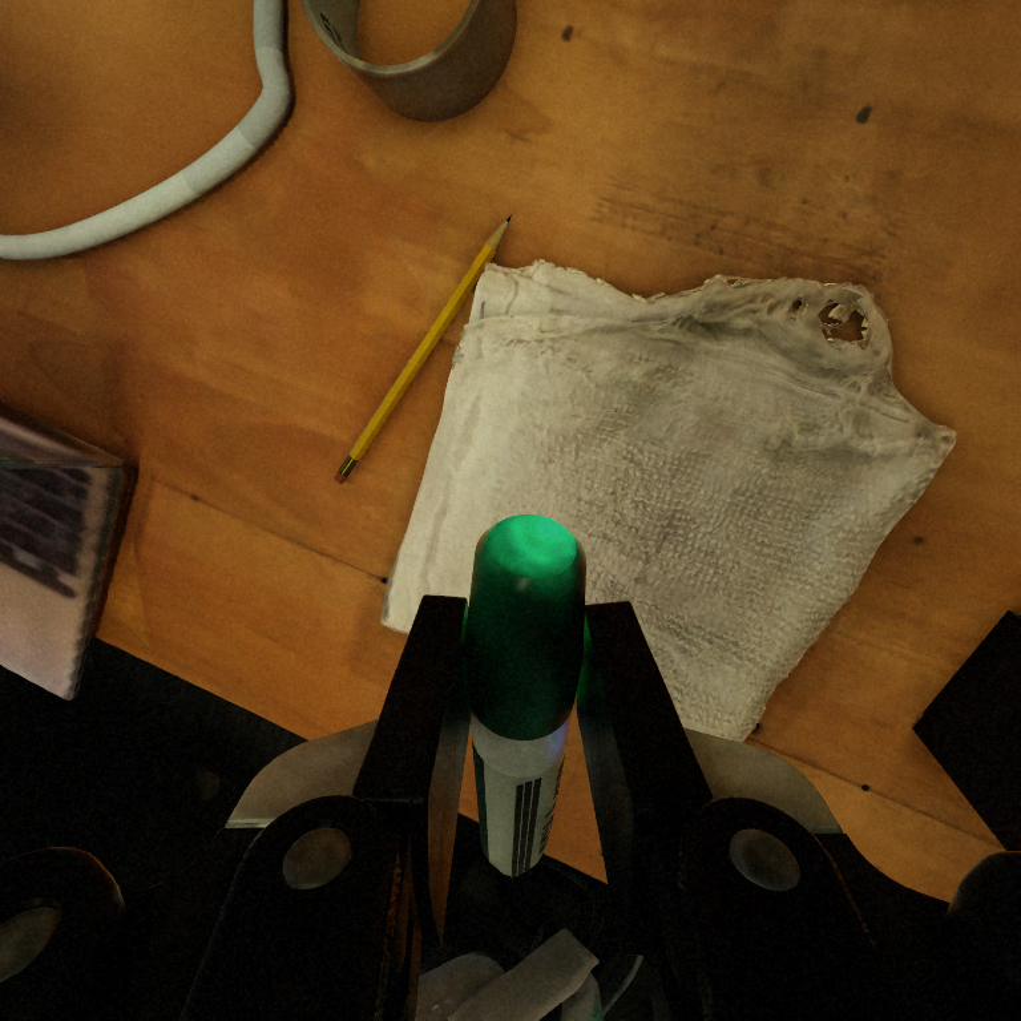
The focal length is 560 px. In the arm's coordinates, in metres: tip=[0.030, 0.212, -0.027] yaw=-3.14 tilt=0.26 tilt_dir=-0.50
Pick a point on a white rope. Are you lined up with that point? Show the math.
White rope: at (262, 109)
Where the gripper would land: (530, 640)
Offset right in the image ≈ -0.185 m
Offset up in the image ≈ 0.176 m
Image right, in the arm's axes = (cos(yaw), sin(yaw)) = (cos(-3.14), sin(-3.14)) = (-1.000, -0.002)
Image up, in the arm's axes = (-sin(yaw), cos(yaw)) = (0.002, -1.000)
Move = offset right × image right + offset up × image up = -0.185 × (-1.000, -0.002) + 0.176 × (0.002, -1.000) = (0.185, -0.176) m
Goal = tip + move = (0.030, 0.212) + (0.185, -0.176) = (0.215, 0.036) m
Distance to move = √(0.185² + (-0.176)²) = 0.255 m
Lined up (within 0.02 m)? 0.255 ≥ 0.02, so no
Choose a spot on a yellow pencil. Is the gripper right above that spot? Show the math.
Yellow pencil: at (410, 374)
Where the gripper would land: (530, 640)
Offset right in the image ≈ -0.112 m
Offset up in the image ≈ 0.043 m
Image right, in the arm's axes = (cos(yaw), sin(yaw)) = (cos(-3.14), sin(-3.14)) = (-1.000, -0.002)
Image up, in the arm's axes = (-sin(yaw), cos(yaw)) = (0.002, -1.000)
Move = offset right × image right + offset up × image up = -0.112 × (-1.000, -0.002) + 0.043 × (0.002, -1.000) = (0.112, -0.043) m
Goal = tip + move = (0.030, 0.212) + (0.112, -0.043) = (0.142, 0.169) m
Distance to move = √(0.112² + (-0.043)²) = 0.120 m
Lined up (within 0.02 m)? 0.120 ≥ 0.02, so no
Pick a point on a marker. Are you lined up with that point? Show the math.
Marker: at (515, 840)
Where the gripper would land: (530, 640)
Offset right in the image ≈ -0.005 m
Offset up in the image ≈ -0.050 m
Image right, in the arm's axes = (cos(yaw), sin(yaw)) = (cos(-3.14), sin(-3.14)) = (-1.000, -0.002)
Image up, in the arm's axes = (-sin(yaw), cos(yaw)) = (0.002, -1.000)
Move = offset right × image right + offset up × image up = -0.005 × (-1.000, -0.002) + (-0.050) × (0.002, -1.000) = (0.005, 0.050) m
Goal = tip + move = (0.030, 0.212) + (0.005, 0.050) = (0.035, 0.262) m
Distance to move = √(0.005² + 0.050²) = 0.050 m
Lined up (within 0.02 m)? 0.050 ≥ 0.02, so no
